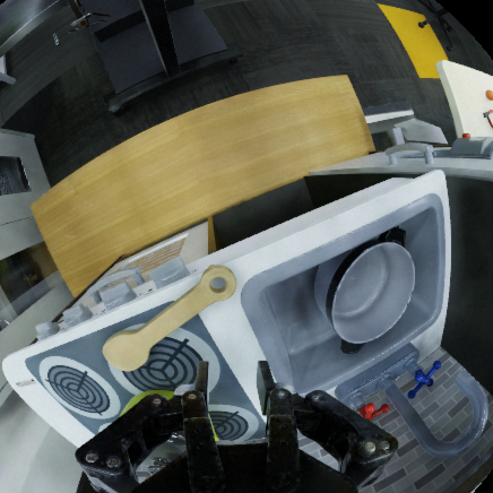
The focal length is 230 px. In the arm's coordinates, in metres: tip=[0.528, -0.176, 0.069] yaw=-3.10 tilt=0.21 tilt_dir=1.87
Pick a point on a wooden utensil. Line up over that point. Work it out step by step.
Wooden utensil: pixel (131, 353)
Going straight down, the gripper lands at: (227, 331)
Gap right in the image ≈ -0.089 m
Gap up in the image ≈ -0.018 m
Image right, in the arm's axes = (cos(yaw), sin(yaw)) = (cos(-3.10), sin(-3.10)) = (-0.999, -0.042)
Image up, in the arm's axes = (-sin(yaw), cos(yaw)) = (0.042, -0.999)
Move = gap right × image right + gap up × image up = -0.089 × (-0.999, -0.042) + (-0.018) × (0.042, -0.999) = (0.088, 0.022) m
Target = tip + move = (0.528, -0.176) + (0.088, 0.022) = (0.616, -0.154) m
Distance to move = √(0.088² + 0.022²) = 0.091 m
Already lined up (within 0.02 m)? 0.091 ≥ 0.02, so no
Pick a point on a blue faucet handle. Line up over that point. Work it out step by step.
Blue faucet handle: pixel (420, 375)
Going straight down, the gripper lands at: (227, 331)
Gap right in the image ≈ 0.220 m
Gap up in the image ≈ -0.054 m
Image right, in the arm's axes = (cos(yaw), sin(yaw)) = (cos(-3.10), sin(-3.10)) = (-0.999, -0.042)
Image up, in the arm's axes = (-sin(yaw), cos(yaw)) = (0.042, -0.999)
Move = gap right × image right + gap up × image up = 0.220 × (-0.999, -0.042) + (-0.054) × (0.042, -0.999) = (-0.222, 0.045) m
Target = tip + move = (0.528, -0.176) + (-0.222, 0.045) = (0.306, -0.131) m
Distance to move = √((-0.222)² + 0.045²) = 0.227 m
Already lined up (within 0.02 m)? 0.227 ≥ 0.02, so no
